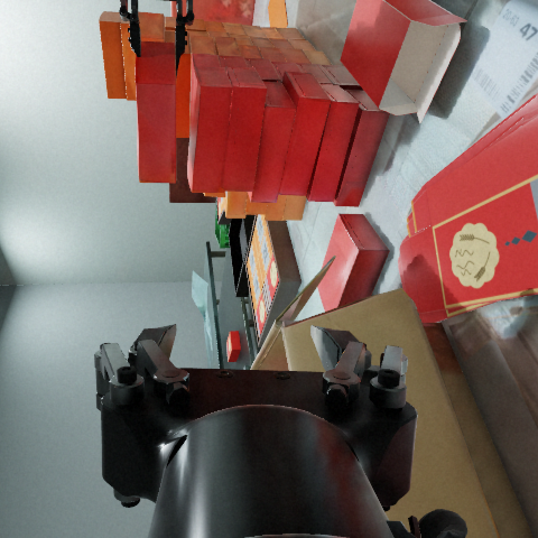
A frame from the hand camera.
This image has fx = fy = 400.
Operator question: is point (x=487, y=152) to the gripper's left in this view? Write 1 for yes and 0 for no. 0
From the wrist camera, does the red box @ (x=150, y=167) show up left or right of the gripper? For the red box @ (x=150, y=167), it's left.
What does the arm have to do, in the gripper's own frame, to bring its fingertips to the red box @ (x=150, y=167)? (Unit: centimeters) Shift 11.9 centimetres left, 12.6 centimetres up and 34.7 centimetres forward.
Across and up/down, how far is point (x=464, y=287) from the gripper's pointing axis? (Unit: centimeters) The sideways and vertical offset from the gripper's axis to point (x=464, y=287) is 23.2 centimetres right and 1.1 centimetres down.
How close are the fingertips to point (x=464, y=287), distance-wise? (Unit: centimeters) Distance is 29.4 centimetres.
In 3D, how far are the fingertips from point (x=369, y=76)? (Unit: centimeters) 44.2 centimetres in a straight line.
